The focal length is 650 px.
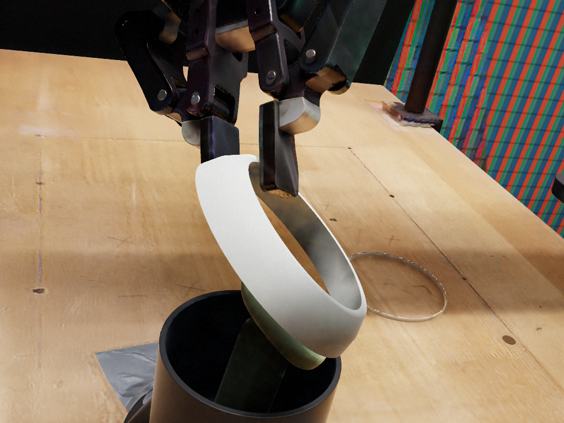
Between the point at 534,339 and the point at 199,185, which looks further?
the point at 534,339

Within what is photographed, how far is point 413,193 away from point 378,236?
105 millimetres

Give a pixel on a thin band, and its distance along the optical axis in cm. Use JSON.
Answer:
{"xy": [402, 260], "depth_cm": 49.6}

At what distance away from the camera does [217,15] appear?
0.29 metres

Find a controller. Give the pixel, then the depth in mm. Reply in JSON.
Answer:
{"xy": [276, 334], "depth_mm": 257}

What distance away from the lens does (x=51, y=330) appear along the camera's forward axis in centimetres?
36.0

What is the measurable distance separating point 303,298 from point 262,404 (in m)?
0.08

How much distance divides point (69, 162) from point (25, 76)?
0.20 m

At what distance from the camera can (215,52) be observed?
284 millimetres

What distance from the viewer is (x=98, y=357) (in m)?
0.35

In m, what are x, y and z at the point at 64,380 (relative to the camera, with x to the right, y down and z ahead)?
(-0.111, 0.086, 0.330)

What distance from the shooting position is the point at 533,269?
1.734 feet

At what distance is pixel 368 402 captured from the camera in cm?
35.8

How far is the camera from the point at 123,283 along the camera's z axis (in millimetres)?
408

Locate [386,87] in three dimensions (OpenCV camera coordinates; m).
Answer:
(0.203, -0.239, 1.255)

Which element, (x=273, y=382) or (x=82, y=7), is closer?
(x=273, y=382)

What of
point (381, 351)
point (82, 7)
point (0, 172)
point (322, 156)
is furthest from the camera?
point (82, 7)

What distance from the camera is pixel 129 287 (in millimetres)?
406

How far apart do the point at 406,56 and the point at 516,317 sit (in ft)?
2.81
